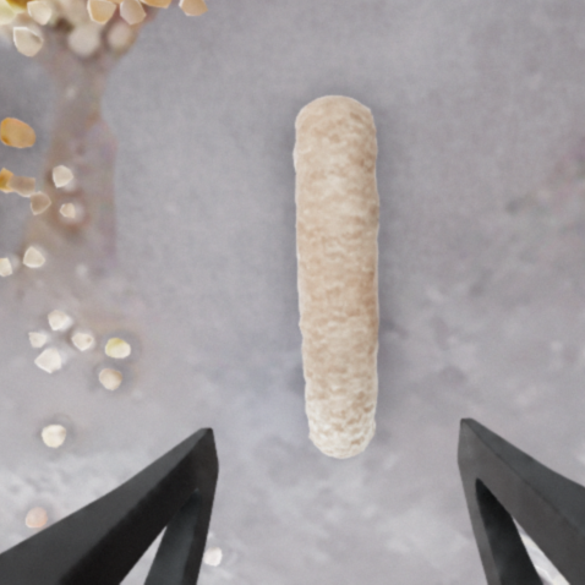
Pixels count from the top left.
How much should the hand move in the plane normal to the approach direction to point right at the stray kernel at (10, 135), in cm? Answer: Left by 10.1 cm, up by 7.3 cm.
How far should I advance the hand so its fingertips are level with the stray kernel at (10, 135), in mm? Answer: 57 mm.
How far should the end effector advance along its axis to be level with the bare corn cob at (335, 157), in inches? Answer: 1.4 in.
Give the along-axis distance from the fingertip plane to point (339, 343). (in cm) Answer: 2.2 cm.
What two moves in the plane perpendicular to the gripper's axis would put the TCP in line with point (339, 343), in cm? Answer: Right by 0.1 cm, up by 1.7 cm.
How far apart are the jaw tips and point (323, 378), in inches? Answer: 0.9 in.
